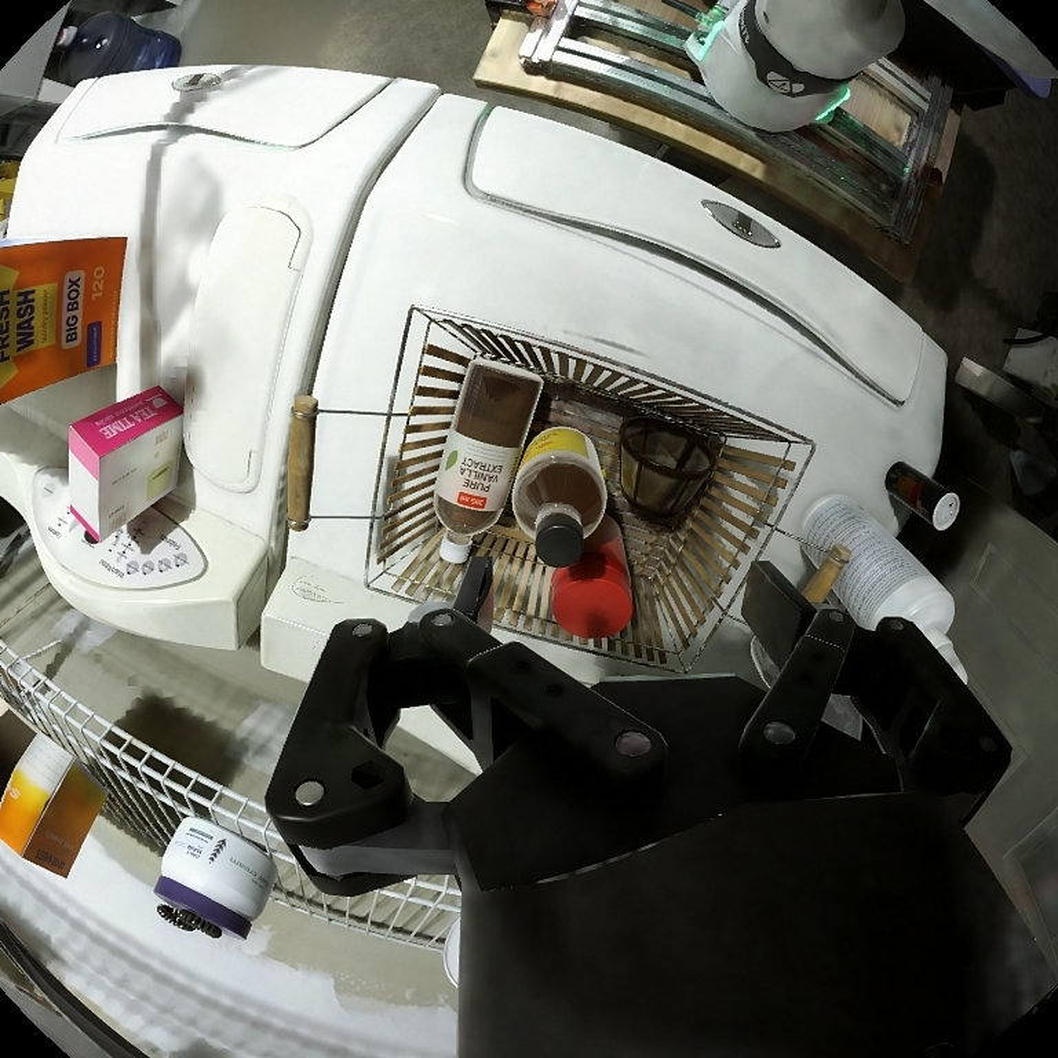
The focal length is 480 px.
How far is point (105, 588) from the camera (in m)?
0.412
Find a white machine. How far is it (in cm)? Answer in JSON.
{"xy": [561, 156], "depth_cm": 36.7}
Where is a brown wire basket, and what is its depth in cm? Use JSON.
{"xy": [817, 593], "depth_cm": 35.7}
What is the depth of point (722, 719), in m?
0.081
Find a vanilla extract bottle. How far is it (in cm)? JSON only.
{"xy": [463, 509], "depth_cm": 40.8}
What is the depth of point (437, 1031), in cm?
36.3
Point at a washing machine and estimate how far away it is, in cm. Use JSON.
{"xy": [305, 112], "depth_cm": 32.9}
